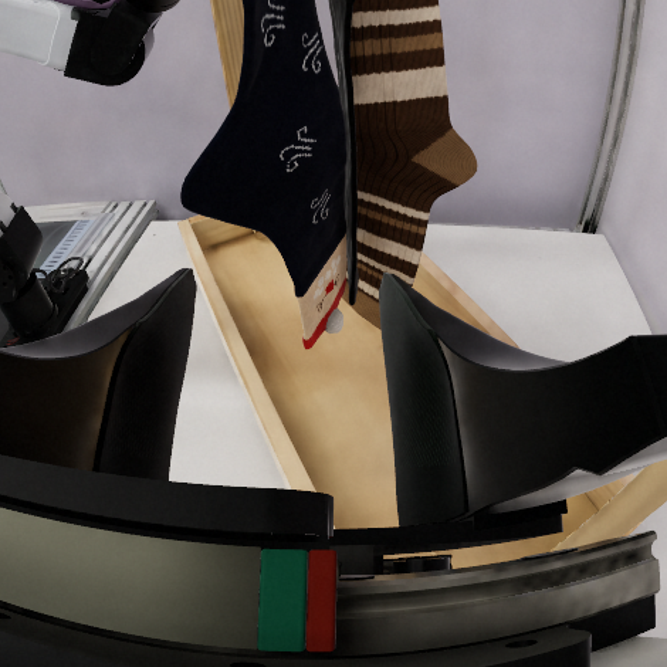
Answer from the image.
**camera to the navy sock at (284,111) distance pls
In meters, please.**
That's 0.186 m.

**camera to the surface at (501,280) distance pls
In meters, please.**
That's 0.548 m.

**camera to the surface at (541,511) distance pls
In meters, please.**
That's 0.077 m.

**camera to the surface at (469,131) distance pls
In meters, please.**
That's 0.593 m.

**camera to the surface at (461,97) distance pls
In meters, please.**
That's 0.556 m.

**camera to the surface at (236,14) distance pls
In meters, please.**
That's 0.398 m.

